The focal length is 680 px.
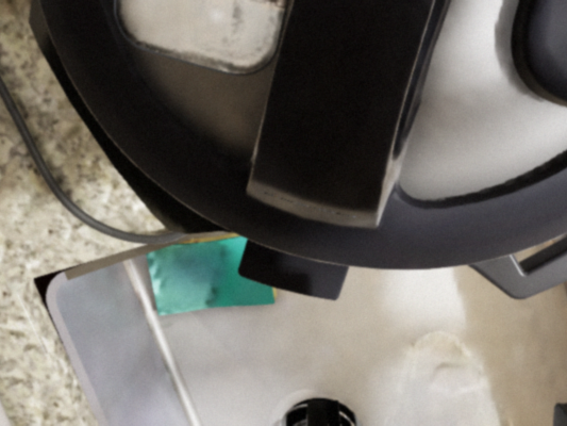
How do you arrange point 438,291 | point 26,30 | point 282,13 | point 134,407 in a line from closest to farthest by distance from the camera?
point 282,13
point 26,30
point 134,407
point 438,291

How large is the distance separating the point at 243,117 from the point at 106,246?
11.72 inches

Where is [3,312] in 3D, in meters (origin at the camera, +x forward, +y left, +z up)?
(0.500, 0.205, -0.073)

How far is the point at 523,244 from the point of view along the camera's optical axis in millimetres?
213

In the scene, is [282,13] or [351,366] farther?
[351,366]

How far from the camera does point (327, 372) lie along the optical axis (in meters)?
0.653

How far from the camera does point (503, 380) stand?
2.066 ft

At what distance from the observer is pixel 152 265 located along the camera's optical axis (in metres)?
0.624

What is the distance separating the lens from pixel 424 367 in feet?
2.096

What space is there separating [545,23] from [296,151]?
7.4 cm

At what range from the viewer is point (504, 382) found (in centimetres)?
63.0

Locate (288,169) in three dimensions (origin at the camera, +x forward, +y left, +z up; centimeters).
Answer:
(17.7, -0.1, 1.1)

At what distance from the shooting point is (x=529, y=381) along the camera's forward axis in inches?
24.65

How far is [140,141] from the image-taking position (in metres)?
0.214

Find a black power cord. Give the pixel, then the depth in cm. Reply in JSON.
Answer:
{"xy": [52, 184], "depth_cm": 46.4}

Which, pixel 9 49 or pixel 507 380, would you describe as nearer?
pixel 9 49

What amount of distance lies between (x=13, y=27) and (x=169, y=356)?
0.343 metres

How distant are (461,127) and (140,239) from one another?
0.307 metres
